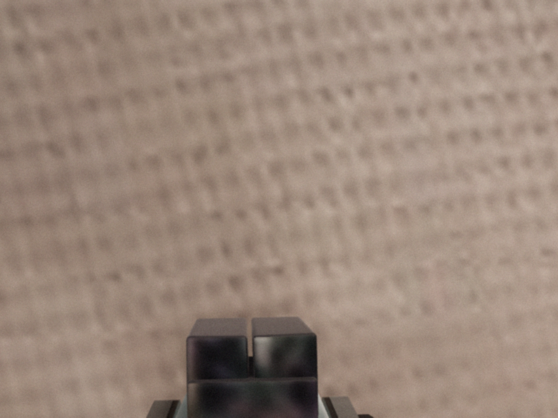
What is the distance between the camera and the surface at (59, 111)? (in meters) Digits only. Answer: 0.181
What's the straight distance from the surface at (408, 44) over to the surface at (479, 221)? (in meters) Digits only. Answer: 0.067
How much distance separates the camera from the surface at (61, 361)? (in meters) Digits only. Answer: 0.184
how far apart the surface at (443, 22) and the surface at (61, 361)
(in meters) Digits only. Answer: 0.177
Is the surface at (203, 168) more distant from the camera than 0.15 m? Yes or no? Answer: yes
What's the camera's distance to the surface at (479, 221)? (in meters) Digits only. Answer: 0.193
Please tell me the depth of the surface at (152, 223) as seen from the camera. (in meters) Digits only. Answer: 0.184
How far back from the lens is the surface at (443, 22)? (in meters) Digits only. Answer: 0.190
